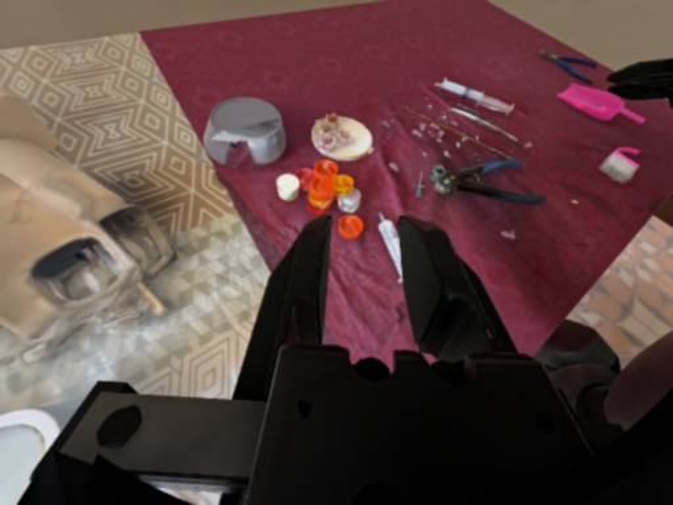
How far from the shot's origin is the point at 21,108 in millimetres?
279

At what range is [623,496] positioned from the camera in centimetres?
1.0

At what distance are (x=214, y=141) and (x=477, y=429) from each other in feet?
1.246

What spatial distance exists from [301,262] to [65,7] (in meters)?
1.241

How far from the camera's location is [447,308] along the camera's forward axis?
0.064m

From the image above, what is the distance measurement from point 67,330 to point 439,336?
30.4 cm

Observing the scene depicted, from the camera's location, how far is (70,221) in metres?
0.245

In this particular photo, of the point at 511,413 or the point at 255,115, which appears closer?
the point at 511,413

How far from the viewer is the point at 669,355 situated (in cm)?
20.8

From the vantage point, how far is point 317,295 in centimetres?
6.4

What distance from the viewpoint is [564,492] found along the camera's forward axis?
1.1 centimetres

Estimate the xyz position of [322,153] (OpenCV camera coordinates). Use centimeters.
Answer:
(-2.1, -14.8, 37.7)

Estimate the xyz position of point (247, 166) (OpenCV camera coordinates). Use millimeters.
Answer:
(-120, -117, 343)

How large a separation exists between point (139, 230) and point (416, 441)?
0.333 metres

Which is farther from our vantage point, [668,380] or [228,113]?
[228,113]

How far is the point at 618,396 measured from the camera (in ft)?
0.776
